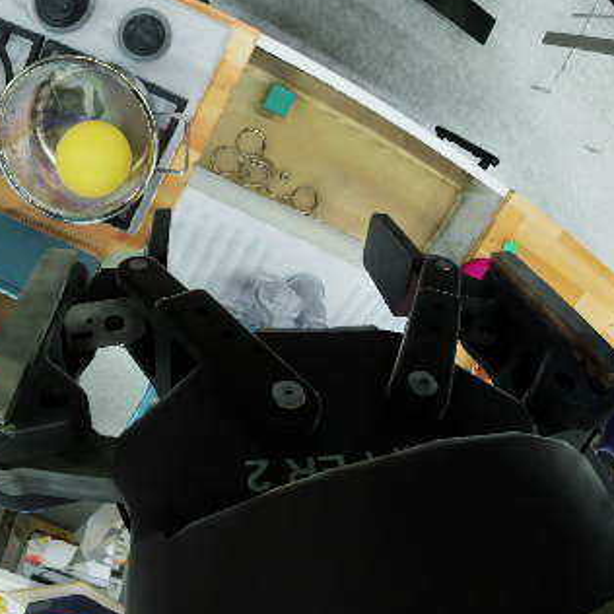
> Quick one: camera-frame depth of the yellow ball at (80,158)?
288 mm.
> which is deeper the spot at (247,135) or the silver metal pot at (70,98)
The spot at (247,135).
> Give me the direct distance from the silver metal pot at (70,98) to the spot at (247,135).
213 mm.
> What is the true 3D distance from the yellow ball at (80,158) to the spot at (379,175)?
363 mm.
